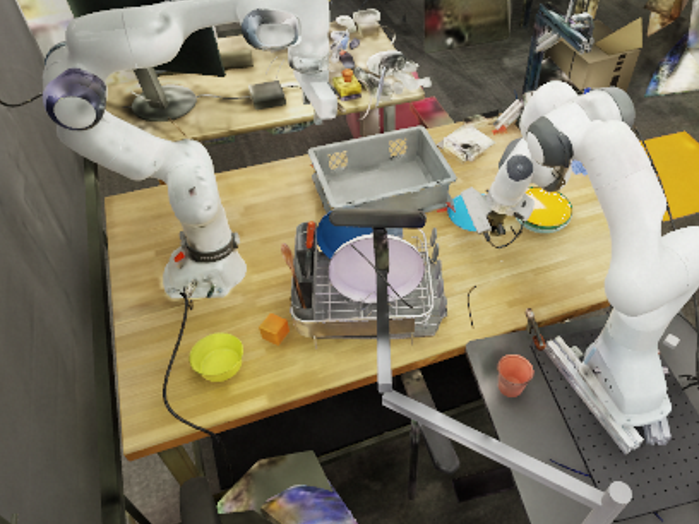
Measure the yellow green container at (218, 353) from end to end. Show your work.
Physical size: about 12.2 cm
Edge pixels: (200, 373), (236, 338)
Size in the image = sqrt((236 - 200)^2 + (373 - 338)^2) = 50 px
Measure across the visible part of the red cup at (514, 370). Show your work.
Physical size: about 9.8 cm
Edge pixels: (514, 354), (514, 397)
Size in the image = 397 - 354 = 43 px
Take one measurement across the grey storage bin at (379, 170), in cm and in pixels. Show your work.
Physical size: about 42.9 cm
Edge pixels: (317, 190), (448, 164)
Size in the image = sqrt((448 - 317)^2 + (190 - 164)^2) = 134 px
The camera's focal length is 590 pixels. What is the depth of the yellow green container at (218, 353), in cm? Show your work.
Depth = focal length * physical size / size in the image = 590 * 12.2 / 50 = 144.0 cm
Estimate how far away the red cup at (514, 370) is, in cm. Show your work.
Depth = focal length * physical size / size in the image = 590 * 9.8 / 43 = 134.5 cm
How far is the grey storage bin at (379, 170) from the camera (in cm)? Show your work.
Depth = focal length * physical size / size in the image = 590 * 42.9 / 134 = 188.9 cm
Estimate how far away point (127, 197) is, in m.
1.875
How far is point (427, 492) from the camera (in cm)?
201.2
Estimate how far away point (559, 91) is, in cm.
122.3
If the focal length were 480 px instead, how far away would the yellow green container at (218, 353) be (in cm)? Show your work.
Depth = focal length * physical size / size in the image = 480 * 12.2 / 50 = 117.1 cm
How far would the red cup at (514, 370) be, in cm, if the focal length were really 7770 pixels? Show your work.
Depth = focal length * physical size / size in the image = 7770 * 9.8 / 43 = 1770.8 cm
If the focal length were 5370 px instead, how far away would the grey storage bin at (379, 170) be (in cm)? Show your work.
Depth = focal length * physical size / size in the image = 5370 * 42.9 / 134 = 1719.2 cm
